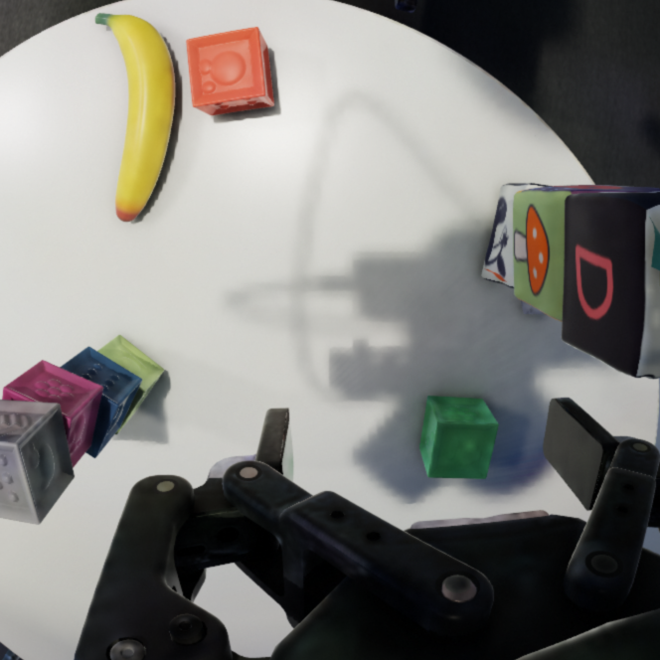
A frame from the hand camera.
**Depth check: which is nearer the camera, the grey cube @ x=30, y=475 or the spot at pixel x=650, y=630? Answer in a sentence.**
Looking at the grey cube @ x=30, y=475 and the spot at pixel x=650, y=630, what sits nearer the lens is the spot at pixel x=650, y=630.

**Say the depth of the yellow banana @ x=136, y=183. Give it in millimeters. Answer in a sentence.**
From the lens, the yellow banana @ x=136, y=183 is about 366mm away.

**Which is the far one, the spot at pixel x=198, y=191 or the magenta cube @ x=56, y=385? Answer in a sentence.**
Between the spot at pixel x=198, y=191 and the magenta cube @ x=56, y=385, the more distant from the lens is the spot at pixel x=198, y=191.

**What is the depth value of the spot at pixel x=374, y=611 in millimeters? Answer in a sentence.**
In camera coordinates, the spot at pixel x=374, y=611 has a depth of 71mm.

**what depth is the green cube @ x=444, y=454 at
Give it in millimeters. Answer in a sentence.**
From the viewpoint of this photo, the green cube @ x=444, y=454 is 408mm away.

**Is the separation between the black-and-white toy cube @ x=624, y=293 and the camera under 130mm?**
no

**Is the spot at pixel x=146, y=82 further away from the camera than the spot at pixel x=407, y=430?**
no

